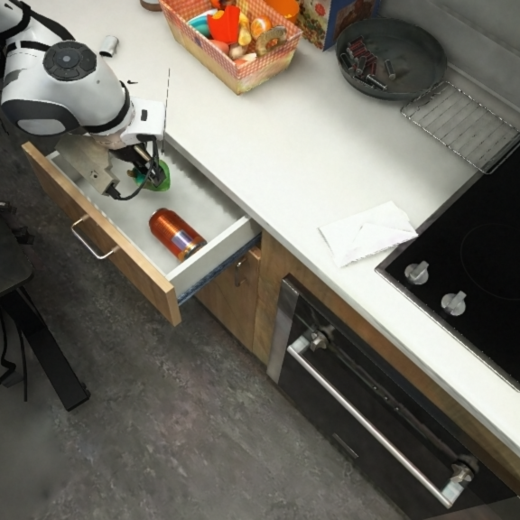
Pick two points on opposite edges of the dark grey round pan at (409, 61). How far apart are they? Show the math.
Actual size ≈ 24.2 cm
Opposite edges: (336, 59), (446, 59)
Size in pixels = 446 - 336 = 110 px
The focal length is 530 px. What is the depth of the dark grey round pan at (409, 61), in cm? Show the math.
Distance = focal length × actual size / size in pixels = 530 × 24.2 / 110 = 116.6 cm
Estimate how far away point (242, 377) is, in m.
1.694
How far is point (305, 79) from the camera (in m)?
1.148
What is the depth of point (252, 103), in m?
1.101
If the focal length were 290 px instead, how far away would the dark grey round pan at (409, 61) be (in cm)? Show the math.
Distance = focal length × actual size / size in pixels = 290 × 24.2 / 110 = 63.8 cm
